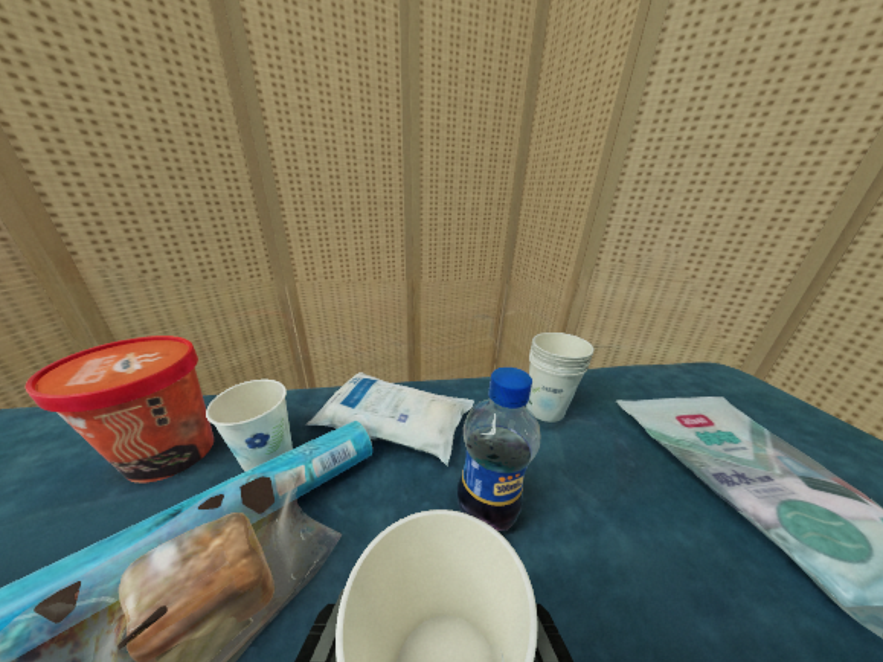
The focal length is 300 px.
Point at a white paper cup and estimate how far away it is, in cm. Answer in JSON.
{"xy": [407, 578], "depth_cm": 15.1}
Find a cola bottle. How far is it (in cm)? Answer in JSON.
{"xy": [482, 479], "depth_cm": 24.3}
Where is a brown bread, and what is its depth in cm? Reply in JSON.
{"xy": [165, 618], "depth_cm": 16.1}
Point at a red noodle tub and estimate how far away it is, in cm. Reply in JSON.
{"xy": [179, 437], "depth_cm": 31.1}
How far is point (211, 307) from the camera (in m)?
0.898
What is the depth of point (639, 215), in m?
0.851
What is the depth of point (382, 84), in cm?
93.7
